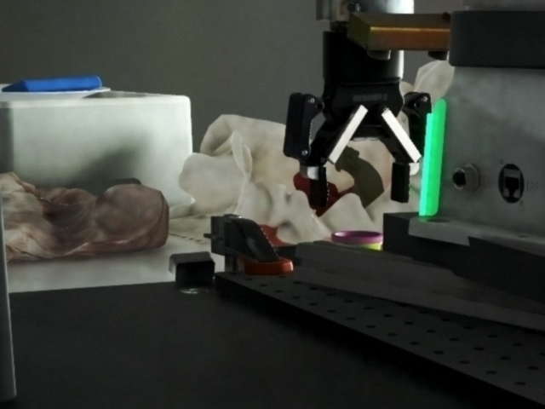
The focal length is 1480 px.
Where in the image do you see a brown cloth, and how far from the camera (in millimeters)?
(58, 232), 1610 millimeters

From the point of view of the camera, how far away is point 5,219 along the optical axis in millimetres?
1553

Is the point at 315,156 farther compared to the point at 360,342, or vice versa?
the point at 315,156

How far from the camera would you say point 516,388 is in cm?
71.5

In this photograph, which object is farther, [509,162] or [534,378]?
[509,162]

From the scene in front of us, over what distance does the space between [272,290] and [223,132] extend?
0.811m

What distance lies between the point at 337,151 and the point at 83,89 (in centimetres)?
60.0

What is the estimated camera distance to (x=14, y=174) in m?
1.607

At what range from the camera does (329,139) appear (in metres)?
1.349

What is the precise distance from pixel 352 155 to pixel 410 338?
757 millimetres

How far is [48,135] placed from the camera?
169.1 cm

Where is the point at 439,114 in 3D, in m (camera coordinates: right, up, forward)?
(0.106, 0.057, 0.940)

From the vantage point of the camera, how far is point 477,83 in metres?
0.923

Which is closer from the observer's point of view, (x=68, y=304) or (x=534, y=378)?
(x=534, y=378)

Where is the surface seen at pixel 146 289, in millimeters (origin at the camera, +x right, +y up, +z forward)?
(-90, -60, 1054)

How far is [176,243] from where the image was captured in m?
1.677

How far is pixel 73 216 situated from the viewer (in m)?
1.652

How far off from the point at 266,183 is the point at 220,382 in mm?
787
